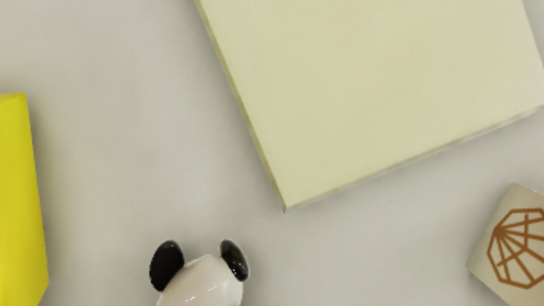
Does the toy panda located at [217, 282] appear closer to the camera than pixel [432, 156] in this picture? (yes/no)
yes

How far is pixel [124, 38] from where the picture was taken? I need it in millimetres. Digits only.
124

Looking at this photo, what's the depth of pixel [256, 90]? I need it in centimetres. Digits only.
12.3

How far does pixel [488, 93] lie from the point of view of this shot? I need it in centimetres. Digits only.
13.2

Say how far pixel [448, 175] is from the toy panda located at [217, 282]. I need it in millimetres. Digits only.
77

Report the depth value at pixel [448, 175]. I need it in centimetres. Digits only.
15.1

